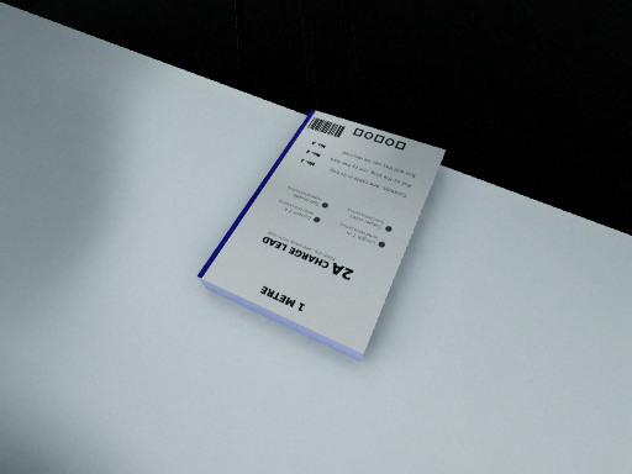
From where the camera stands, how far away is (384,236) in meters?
0.218

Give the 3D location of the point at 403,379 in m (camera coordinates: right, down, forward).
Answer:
(0.047, 0.076, 0.197)

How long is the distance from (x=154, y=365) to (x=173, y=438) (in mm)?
40

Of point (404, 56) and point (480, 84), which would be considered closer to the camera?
point (480, 84)

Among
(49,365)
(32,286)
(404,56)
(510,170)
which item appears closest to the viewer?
(49,365)

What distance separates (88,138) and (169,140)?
0.068 meters

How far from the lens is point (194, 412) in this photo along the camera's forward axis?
0.629ft

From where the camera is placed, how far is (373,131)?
0.262 metres

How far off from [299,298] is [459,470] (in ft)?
0.372

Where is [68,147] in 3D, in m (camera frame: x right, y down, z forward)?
(-0.197, -0.071, 0.292)

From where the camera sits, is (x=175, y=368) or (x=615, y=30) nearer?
(x=175, y=368)

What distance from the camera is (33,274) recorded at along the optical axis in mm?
236

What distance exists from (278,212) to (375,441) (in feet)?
0.448

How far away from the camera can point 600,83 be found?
1.398 meters

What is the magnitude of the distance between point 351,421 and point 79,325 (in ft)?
0.547

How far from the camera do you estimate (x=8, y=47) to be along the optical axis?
36.5 cm

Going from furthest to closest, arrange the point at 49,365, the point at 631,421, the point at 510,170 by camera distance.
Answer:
1. the point at 510,170
2. the point at 49,365
3. the point at 631,421

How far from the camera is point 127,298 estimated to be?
0.226 metres

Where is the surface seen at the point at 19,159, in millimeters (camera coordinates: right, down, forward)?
(-233, -60, 287)

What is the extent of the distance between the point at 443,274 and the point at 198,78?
10.62 inches

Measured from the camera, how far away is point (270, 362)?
0.203m

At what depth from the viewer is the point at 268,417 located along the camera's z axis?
7.46 inches
